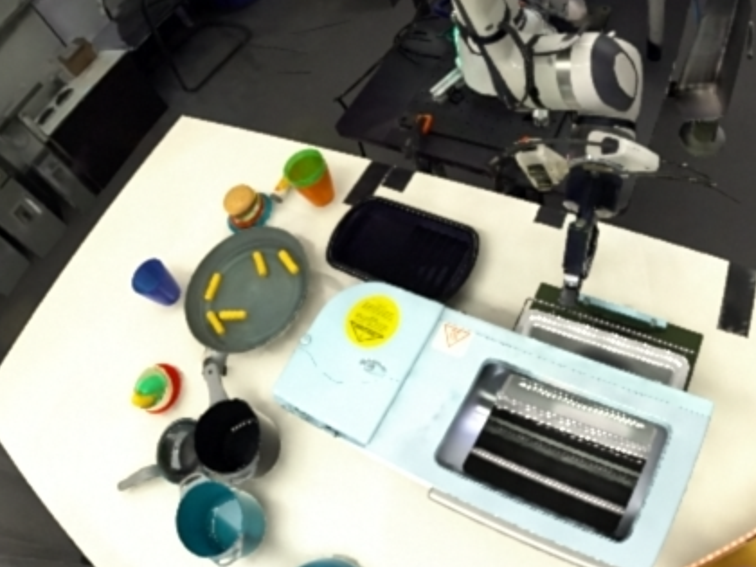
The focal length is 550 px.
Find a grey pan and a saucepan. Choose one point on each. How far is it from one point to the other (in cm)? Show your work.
Grey pan: pixel (265, 319), depth: about 91.4 cm
Saucepan: pixel (240, 441), depth: about 80.3 cm
Offset across the image: about 18.2 cm
Depth offset = 91.4 - 80.3 = 11.1 cm
Distance = sqrt(offset across the image^2 + depth offset^2) = sqrt(18.2^2 + 11.1^2) = 21.3 cm
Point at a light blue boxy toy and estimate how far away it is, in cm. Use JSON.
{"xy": [564, 503], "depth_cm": 56.2}
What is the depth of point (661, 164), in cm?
163.8
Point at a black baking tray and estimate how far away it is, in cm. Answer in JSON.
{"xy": [373, 242], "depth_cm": 93.4}
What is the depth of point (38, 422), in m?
0.964
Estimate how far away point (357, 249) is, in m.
0.937
